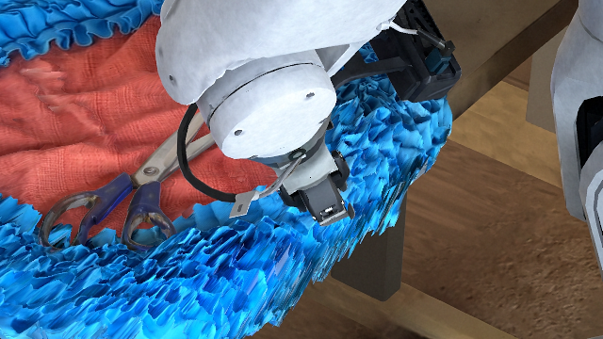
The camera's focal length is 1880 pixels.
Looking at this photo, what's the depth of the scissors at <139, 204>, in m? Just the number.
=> 1.45
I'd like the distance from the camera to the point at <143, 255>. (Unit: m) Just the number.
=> 1.40
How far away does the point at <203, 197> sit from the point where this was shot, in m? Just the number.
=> 1.49
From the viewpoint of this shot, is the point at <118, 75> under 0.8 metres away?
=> No.
